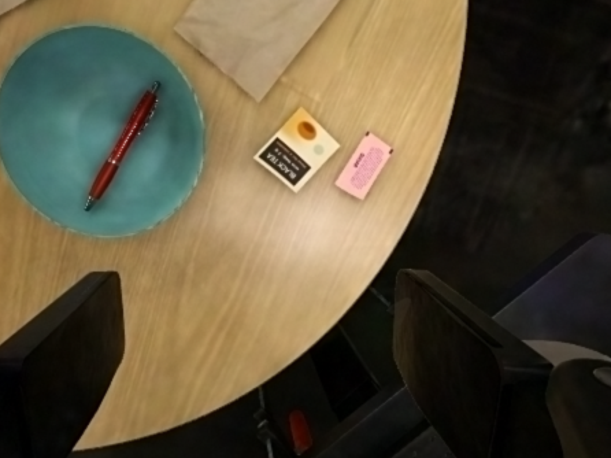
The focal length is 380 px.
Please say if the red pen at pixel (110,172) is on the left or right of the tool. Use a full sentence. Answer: In this image, the red pen at pixel (110,172) sits on the gripper's left.
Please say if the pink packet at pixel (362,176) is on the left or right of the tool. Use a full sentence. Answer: In this image, the pink packet at pixel (362,176) sits on the gripper's right.
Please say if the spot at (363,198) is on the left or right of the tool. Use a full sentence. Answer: In this image, the spot at (363,198) sits on the gripper's right.
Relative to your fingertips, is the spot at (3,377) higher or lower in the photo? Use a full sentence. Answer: The spot at (3,377) is lower in the photo.
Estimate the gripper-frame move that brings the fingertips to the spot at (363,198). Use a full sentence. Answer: It's 11.2 cm right, 1.7 cm down and 31.2 cm forward in the gripper's frame.
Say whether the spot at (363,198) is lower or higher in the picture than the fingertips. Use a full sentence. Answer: The spot at (363,198) is higher in the picture.
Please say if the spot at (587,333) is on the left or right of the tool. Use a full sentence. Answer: In this image, the spot at (587,333) sits on the gripper's right.
